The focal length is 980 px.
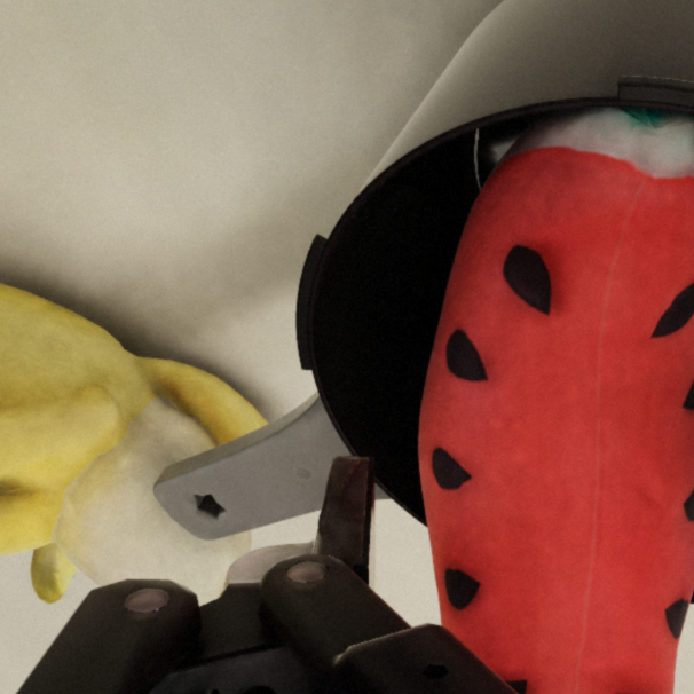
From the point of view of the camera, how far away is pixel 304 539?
342mm

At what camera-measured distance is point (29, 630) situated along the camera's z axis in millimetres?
409

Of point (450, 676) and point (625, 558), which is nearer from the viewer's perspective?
point (450, 676)

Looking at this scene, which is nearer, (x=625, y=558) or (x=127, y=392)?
(x=625, y=558)

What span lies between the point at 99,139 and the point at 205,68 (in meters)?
0.038

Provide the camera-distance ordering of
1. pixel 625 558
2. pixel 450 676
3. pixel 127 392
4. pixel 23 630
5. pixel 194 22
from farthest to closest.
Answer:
pixel 23 630 > pixel 127 392 > pixel 194 22 > pixel 625 558 > pixel 450 676

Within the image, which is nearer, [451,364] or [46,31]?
[451,364]

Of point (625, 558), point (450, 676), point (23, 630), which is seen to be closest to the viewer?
point (450, 676)

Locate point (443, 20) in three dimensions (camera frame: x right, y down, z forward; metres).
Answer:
(0.022, -0.074, 0.225)

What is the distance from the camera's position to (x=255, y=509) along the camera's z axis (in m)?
0.238

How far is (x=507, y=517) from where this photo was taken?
164 mm

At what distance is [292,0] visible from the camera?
0.754ft

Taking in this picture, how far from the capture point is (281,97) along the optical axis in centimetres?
24.5

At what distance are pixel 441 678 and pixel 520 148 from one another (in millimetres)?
88

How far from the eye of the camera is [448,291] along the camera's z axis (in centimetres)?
17.1

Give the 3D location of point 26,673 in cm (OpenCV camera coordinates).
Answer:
(-13.9, 14.2, 43.0)

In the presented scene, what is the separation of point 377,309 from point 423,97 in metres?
0.059

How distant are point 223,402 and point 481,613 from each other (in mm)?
140

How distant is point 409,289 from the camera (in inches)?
8.85

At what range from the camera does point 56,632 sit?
0.406 meters

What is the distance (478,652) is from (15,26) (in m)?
0.185

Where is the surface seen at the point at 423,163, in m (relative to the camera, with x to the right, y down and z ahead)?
(0.017, -0.041, 0.223)

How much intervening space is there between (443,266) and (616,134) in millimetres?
105
